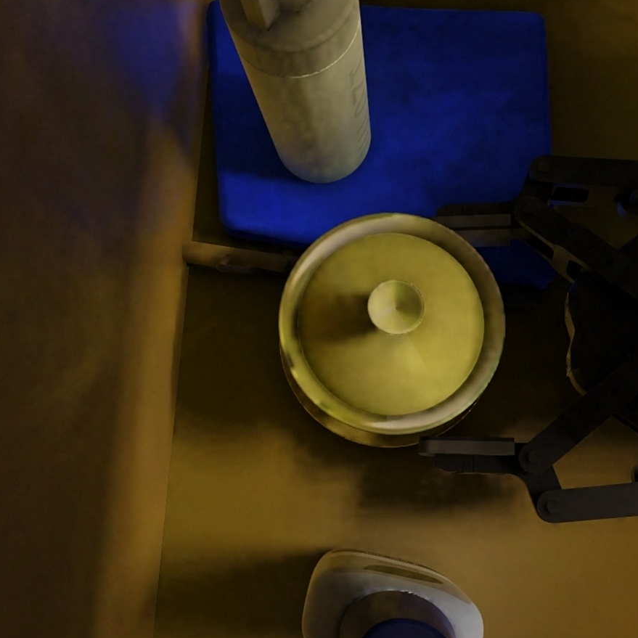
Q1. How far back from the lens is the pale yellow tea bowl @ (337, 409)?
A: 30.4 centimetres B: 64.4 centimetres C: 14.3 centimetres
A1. A: 30.4 centimetres

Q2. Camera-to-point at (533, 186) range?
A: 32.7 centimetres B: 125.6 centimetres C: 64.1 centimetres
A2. A: 32.7 centimetres

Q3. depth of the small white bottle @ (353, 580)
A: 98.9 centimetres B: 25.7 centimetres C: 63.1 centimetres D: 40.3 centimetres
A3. B: 25.7 centimetres

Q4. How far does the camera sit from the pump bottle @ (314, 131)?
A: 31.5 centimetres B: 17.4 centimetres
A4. A: 31.5 centimetres

